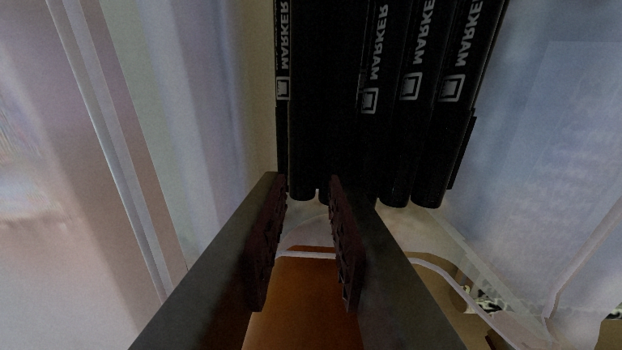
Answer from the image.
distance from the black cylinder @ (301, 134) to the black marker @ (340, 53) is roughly 0.034 m
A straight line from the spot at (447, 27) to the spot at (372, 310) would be 0.092 m long.
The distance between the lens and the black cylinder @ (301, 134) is 0.078 m.
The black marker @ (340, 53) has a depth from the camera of 0.068 m.
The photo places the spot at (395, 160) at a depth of 0.082 m.
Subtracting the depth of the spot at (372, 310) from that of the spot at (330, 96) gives 0.047 m.
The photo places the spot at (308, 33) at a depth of 0.067 m.
